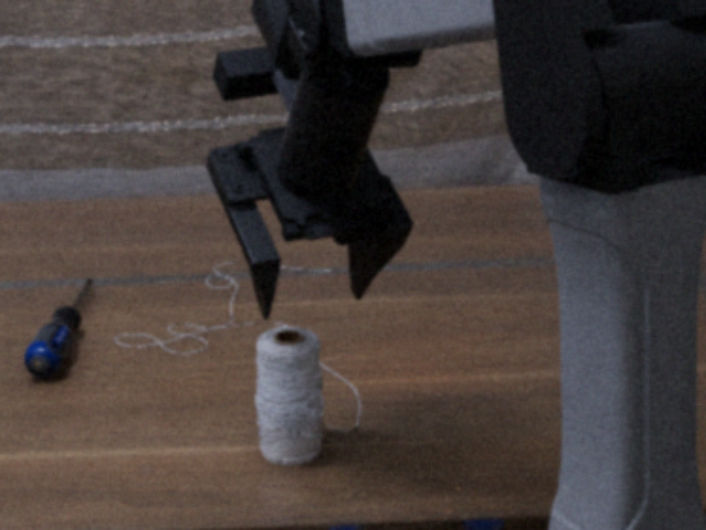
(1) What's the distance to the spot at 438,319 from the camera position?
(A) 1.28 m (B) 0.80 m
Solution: (A)
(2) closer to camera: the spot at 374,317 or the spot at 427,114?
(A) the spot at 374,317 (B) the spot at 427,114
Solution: (A)
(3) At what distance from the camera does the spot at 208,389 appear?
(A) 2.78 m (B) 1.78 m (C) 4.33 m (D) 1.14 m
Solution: (D)
